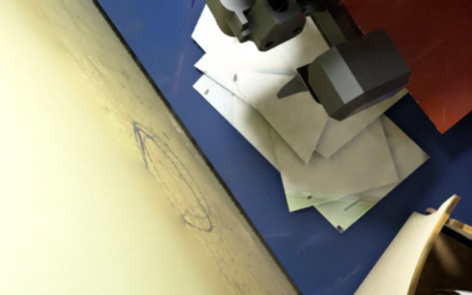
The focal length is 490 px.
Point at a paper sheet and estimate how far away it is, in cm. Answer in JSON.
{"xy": [351, 206], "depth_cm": 44.6}
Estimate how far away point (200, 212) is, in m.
0.368
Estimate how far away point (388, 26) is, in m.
0.395
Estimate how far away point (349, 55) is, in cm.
29.3
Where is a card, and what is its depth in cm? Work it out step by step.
Pixel: (319, 180)
Edge pixels: (279, 167), (387, 141)
Span in pixels = √((387 - 279)² + (167 - 141)²) = 111 px
Actual span ≈ 10.0 cm
Distance from the camera = focal length · actual span / span in pixels = 490 · 10.0 / 111 = 44.1 cm
